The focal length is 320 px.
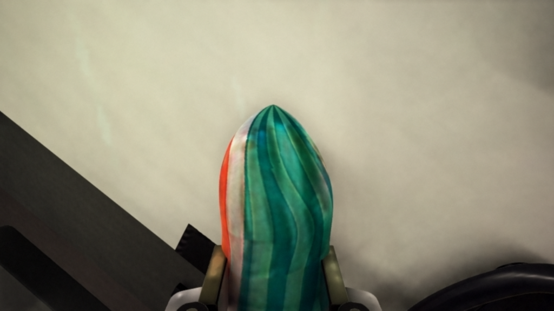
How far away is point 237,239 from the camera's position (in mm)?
131

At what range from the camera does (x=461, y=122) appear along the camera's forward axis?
161 millimetres

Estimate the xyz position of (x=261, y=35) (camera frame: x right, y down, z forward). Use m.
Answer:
(-0.009, -0.067, 0.182)

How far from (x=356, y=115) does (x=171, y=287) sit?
1.523 m

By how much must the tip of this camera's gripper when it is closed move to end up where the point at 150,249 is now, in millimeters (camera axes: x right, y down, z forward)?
(-557, 367, 1279)

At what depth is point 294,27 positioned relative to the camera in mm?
175

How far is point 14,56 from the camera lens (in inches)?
10.08

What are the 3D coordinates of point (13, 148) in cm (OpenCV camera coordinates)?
(-125.6, -3.5, 154.9)

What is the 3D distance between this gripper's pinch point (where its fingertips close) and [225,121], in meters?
0.095

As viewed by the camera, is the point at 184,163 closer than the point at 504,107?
No

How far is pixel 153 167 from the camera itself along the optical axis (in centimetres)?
24.2

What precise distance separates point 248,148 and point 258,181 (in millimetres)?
16

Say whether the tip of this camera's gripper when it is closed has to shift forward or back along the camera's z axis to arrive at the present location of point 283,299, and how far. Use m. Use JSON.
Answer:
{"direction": "back", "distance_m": 0.020}

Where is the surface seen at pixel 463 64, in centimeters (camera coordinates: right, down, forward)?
(8.8, -4.3, 15.3)

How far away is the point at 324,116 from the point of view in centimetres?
18.4

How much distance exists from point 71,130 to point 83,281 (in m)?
1.802

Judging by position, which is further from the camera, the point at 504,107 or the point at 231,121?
the point at 231,121

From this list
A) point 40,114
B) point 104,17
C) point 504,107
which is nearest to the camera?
point 504,107

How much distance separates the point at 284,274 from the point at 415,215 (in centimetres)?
9.2

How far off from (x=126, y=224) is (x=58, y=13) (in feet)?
4.510

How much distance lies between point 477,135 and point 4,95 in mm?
352

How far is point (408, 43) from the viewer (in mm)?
158

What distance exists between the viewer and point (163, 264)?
1436 mm

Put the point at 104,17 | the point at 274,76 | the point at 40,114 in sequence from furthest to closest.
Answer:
the point at 40,114 > the point at 104,17 > the point at 274,76

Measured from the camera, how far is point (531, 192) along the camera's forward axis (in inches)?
6.29

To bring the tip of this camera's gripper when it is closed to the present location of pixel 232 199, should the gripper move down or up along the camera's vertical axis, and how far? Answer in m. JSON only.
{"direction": "up", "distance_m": 0.033}

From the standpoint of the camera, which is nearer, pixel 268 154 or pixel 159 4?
pixel 268 154
